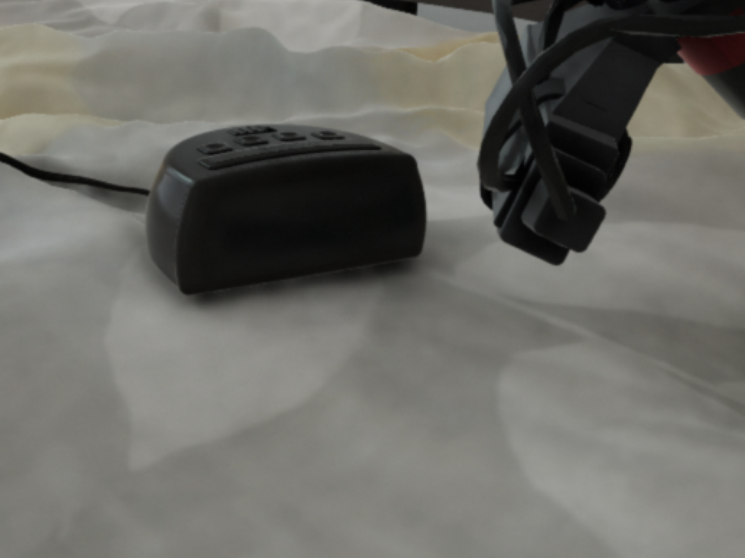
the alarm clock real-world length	4.0 in.
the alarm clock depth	21.2 in.
